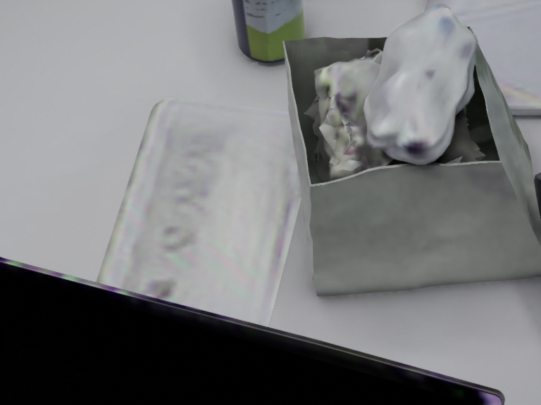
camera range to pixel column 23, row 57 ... 102.7 cm
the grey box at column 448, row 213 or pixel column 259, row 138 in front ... the grey box at column 448, row 213
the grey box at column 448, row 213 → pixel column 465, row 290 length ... 8.1 cm
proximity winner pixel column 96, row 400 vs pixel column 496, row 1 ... pixel column 96, row 400
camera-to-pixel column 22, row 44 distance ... 103.4 cm
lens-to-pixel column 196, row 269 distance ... 91.4 cm
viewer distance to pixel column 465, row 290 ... 89.0 cm
